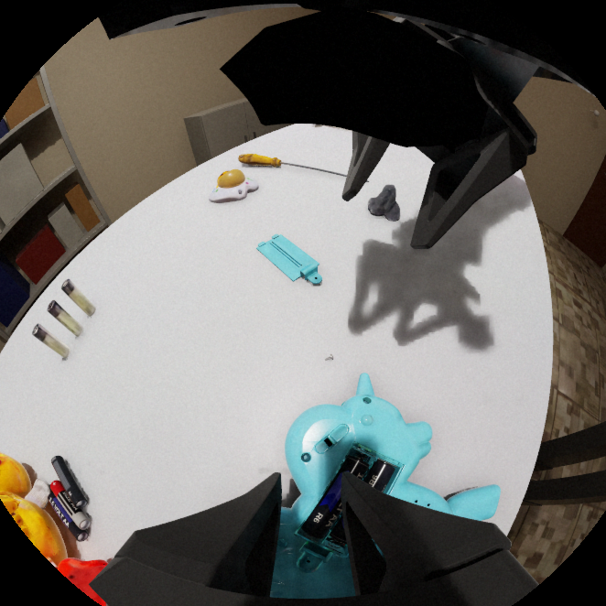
**Find the depth of the turquoise battery cover @ (293, 267). Use cm.**
The turquoise battery cover @ (293, 267) sits about 21.7 cm away.

**Depth estimate for the yellow screwdriver @ (274, 161), please. Use cm.**
Maybe 34.3 cm.

**Compute the norm of the vector from the yellow screwdriver @ (274, 161) to the turquoise battery cover @ (293, 267). Use cm.**
I get 23.1 cm.

**Checking: how far is the surface at (186, 304) from my camera right now (cm)?**
20.3 cm or so.

**How far back from the lens is the surface at (439, 363) (cm)?**
Roughly 15.8 cm.

**Camera distance of the surface at (120, 281) (cm)?**
Maybe 22.9 cm.

